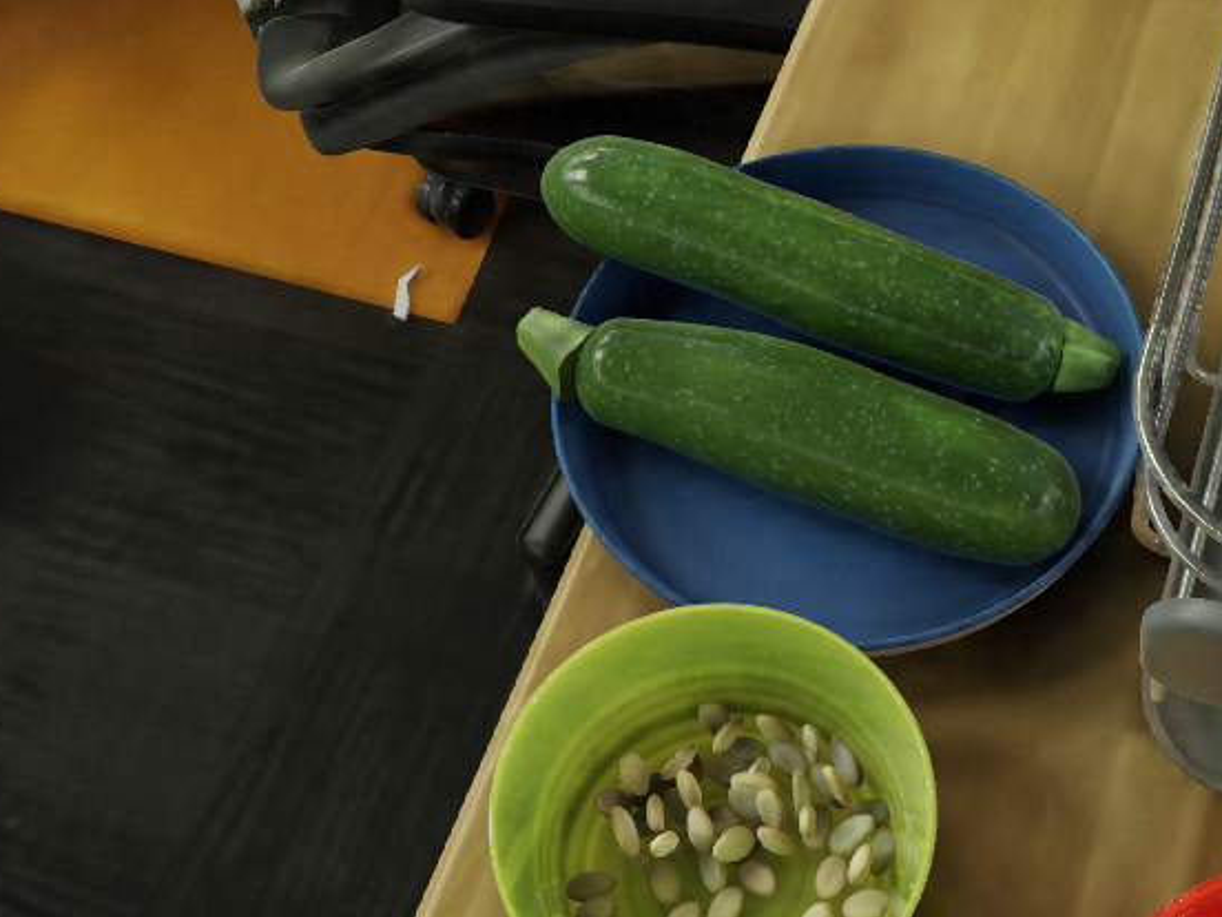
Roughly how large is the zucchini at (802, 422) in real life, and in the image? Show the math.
True size ~ 18.5 cm
Edge pixels: (521, 321), (1078, 523)
Size in the image = sqrt((1078 - 521)**2 + (523 - 321)**2) = 592 px
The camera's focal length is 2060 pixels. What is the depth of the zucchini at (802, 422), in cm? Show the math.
Depth = focal length * true size / size in the image = 2060 * 18.5 / 592 = 64.4 cm
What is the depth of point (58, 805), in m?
1.456
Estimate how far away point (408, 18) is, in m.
1.011
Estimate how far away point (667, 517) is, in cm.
64.9
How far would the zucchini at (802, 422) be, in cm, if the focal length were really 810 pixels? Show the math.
Depth = focal length * true size / size in the image = 810 * 18.5 / 592 = 25.3 cm
